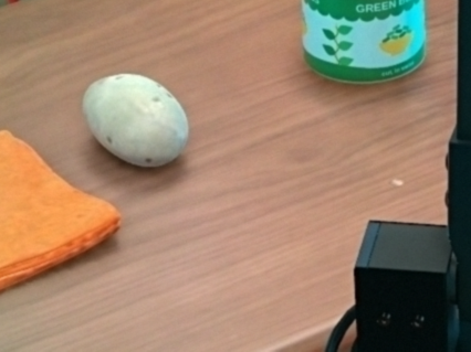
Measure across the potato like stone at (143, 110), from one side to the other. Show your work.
Actual span ≈ 4.0 cm
Edge pixels: (106, 148), (165, 89)
Span in pixels = √((165 - 106)² + (148 - 89)²) = 83 px
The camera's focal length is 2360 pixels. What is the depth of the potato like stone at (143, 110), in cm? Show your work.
Distance from the camera = focal length · actual span / span in pixels = 2360 · 4.0 / 83 = 113.7 cm
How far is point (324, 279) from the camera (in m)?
1.044
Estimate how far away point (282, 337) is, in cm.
100.9
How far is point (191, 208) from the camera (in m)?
1.093
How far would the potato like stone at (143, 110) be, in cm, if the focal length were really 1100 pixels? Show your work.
Distance from the camera = focal length · actual span / span in pixels = 1100 · 4.0 / 83 = 53.0 cm
